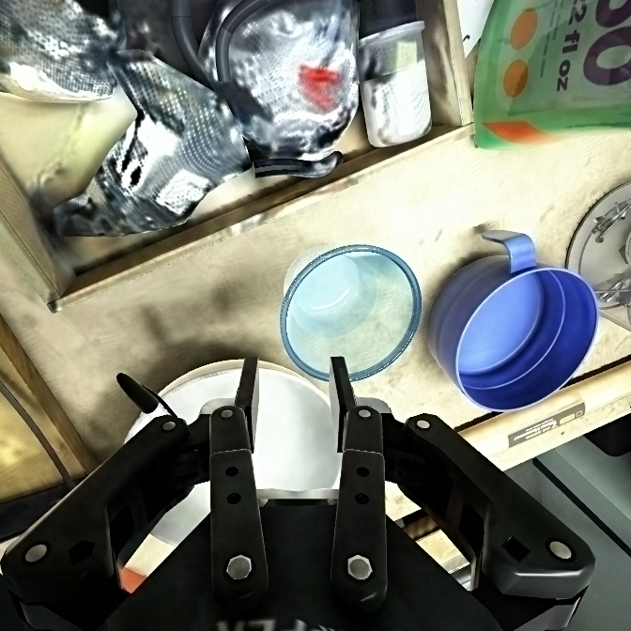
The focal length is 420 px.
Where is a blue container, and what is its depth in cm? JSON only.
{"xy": [514, 309], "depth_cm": 32.5}
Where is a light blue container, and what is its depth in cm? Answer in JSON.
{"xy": [376, 294], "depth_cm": 26.6}
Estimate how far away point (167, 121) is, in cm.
19.7
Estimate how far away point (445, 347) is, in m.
0.28
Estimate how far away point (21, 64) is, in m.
0.19
